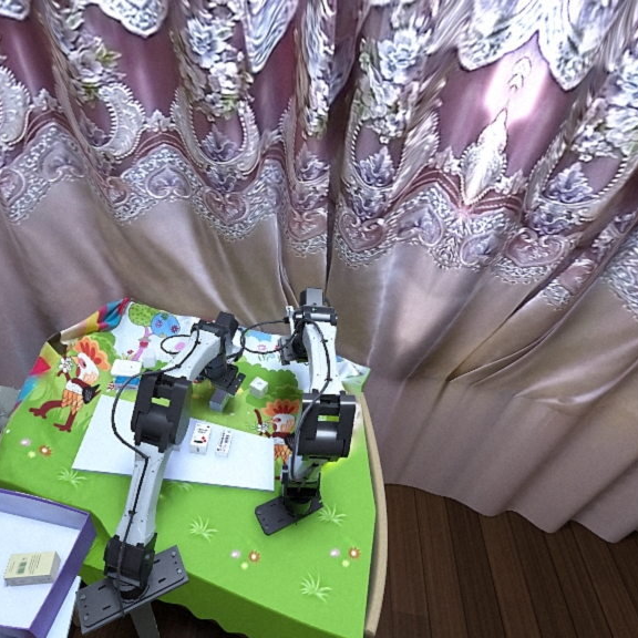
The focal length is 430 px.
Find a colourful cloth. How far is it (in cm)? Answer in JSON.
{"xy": [85, 327], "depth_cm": 130.5}
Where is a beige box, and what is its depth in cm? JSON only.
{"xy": [27, 574], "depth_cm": 94.5}
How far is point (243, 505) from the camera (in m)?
1.045
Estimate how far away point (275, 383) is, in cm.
134.3
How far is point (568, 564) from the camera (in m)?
1.570
